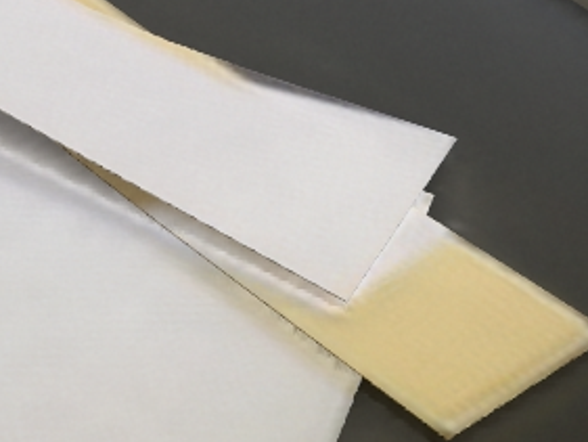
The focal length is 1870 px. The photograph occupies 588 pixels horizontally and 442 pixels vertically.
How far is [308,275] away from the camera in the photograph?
0.252 metres

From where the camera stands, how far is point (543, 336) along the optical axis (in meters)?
0.247

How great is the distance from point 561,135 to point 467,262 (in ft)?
0.128

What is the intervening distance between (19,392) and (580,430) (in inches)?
2.78

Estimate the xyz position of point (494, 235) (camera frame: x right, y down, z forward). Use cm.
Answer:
(2.9, 0.2, 26.7)

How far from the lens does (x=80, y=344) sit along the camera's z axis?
242mm

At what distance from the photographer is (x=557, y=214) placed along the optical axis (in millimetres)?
271

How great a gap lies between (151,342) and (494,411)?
1.77 inches

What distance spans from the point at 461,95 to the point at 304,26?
3.1cm

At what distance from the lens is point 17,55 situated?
0.284 meters

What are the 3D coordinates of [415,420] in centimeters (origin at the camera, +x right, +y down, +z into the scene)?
(1.5, 2.5, 23.6)

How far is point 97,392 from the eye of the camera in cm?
23.5

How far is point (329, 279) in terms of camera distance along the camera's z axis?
251 mm

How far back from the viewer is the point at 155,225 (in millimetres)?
263
